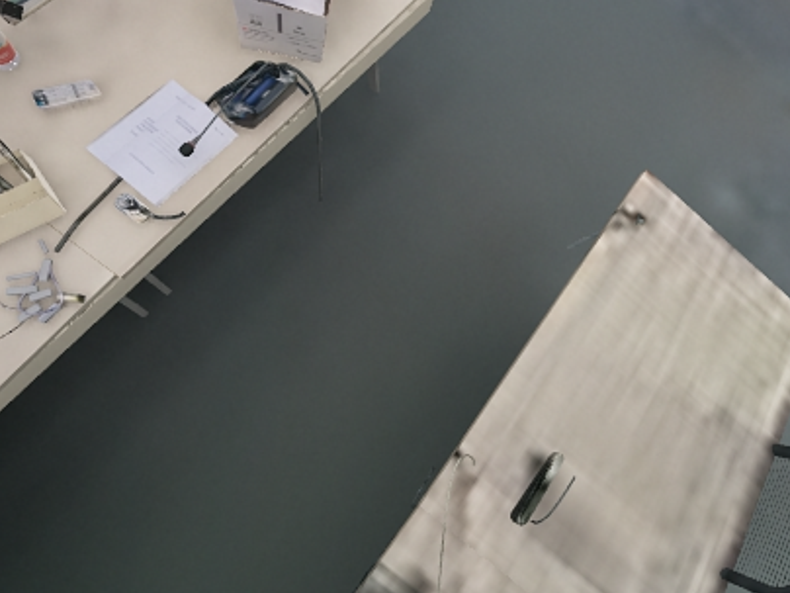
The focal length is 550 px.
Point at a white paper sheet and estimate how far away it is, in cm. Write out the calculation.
Location: (159, 159)
Opposite edges: (121, 177), (204, 103)
Size in the image = √((204 - 121)² + (177 - 103)²) = 111 px
Actual size ≈ 28.3 cm
Distance from the camera = focal length × actual size / size in the image = 550 × 28.3 / 111 = 140.2 cm
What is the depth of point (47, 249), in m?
1.305
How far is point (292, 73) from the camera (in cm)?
152.4
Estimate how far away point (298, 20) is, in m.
1.418
